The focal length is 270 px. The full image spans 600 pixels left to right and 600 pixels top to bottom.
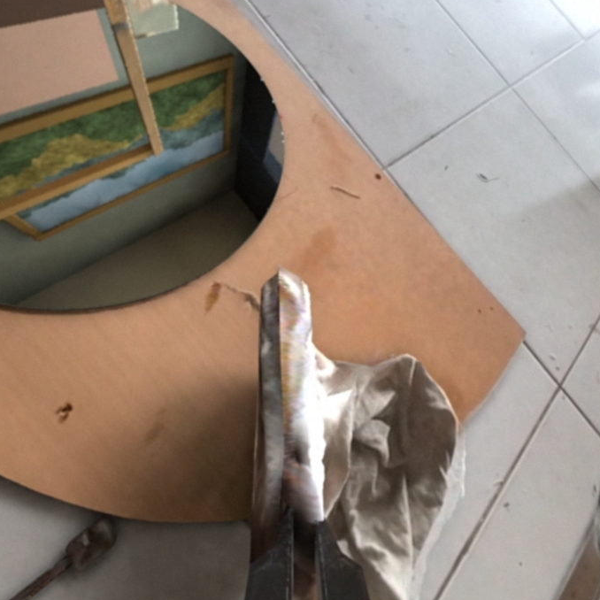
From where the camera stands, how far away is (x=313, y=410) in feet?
0.44

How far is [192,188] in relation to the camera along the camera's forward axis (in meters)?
0.22

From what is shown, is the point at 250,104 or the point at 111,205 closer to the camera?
the point at 111,205

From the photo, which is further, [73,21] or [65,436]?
[73,21]

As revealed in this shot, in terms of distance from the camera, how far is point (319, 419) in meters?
0.13

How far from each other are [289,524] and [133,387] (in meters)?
0.14

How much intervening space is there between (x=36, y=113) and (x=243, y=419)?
0.29 metres

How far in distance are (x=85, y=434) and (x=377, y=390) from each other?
197mm

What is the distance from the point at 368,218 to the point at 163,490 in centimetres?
27.6

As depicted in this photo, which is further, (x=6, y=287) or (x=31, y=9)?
(x=31, y=9)

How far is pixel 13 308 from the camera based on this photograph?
0.590 ft

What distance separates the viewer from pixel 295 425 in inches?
5.13

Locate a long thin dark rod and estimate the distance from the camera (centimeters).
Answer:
(87, 542), 17.4 centimeters

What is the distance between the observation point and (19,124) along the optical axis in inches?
7.64

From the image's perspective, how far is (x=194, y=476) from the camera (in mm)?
195

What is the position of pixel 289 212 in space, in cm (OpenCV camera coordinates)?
(-1.0, -8.5, 24.9)

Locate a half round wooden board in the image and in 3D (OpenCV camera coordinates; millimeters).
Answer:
[45,406], at (-163, 66, 178)

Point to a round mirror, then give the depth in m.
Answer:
(78, 184), 0.199 m

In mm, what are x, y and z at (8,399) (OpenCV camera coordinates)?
(-182, 60, 173)

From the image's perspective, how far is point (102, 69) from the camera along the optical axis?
21.8 centimetres
